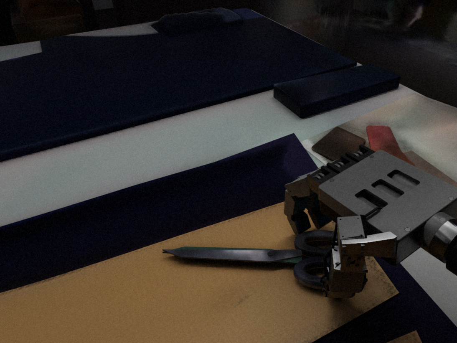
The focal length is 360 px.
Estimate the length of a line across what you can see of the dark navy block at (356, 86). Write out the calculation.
Actual size ≈ 33.5 cm
Endpoints: (280, 102), (401, 77)
Size in pixels = √((401 - 280)² + (102 - 77)²) = 124 px
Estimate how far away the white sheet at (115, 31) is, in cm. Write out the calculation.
Actual size ≈ 28.6 cm
Endpoints: (71, 36), (152, 27)
Size in pixels = √((152 - 71)² + (36 - 27)²) = 81 px
Distance from the camera = focal length · actual size / size in pixels = 360 · 28.6 / 81 = 127.1 cm
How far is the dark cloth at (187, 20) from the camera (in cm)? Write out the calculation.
Actual size ≈ 31.6 cm
Endpoints: (154, 26), (235, 13)
Size in pixels = √((235 - 154)² + (26 - 13)²) = 82 px
Distance from the camera = focal length · actual size / size in pixels = 360 · 31.6 / 82 = 138.7 cm
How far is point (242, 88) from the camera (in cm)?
95.3
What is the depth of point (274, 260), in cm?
50.4
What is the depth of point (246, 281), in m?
0.497
